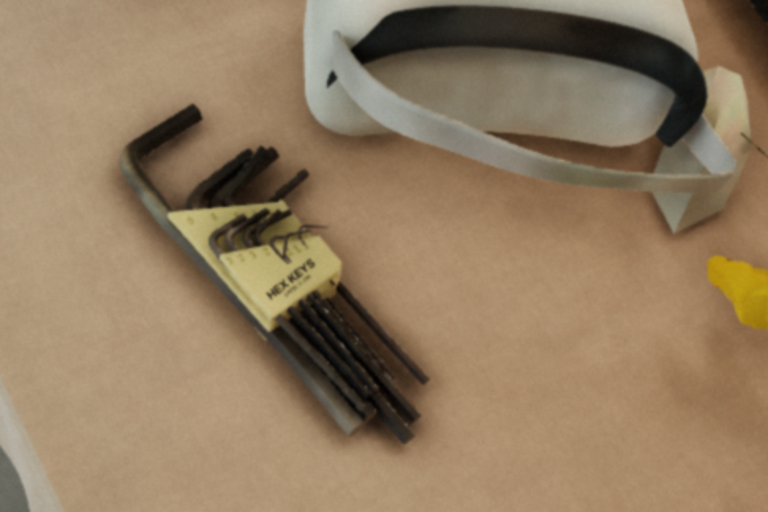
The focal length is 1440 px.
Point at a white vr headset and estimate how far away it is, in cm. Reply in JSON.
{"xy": [591, 78], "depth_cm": 67.1}
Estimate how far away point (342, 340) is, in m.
0.650
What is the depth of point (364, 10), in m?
0.656
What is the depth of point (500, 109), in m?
0.696
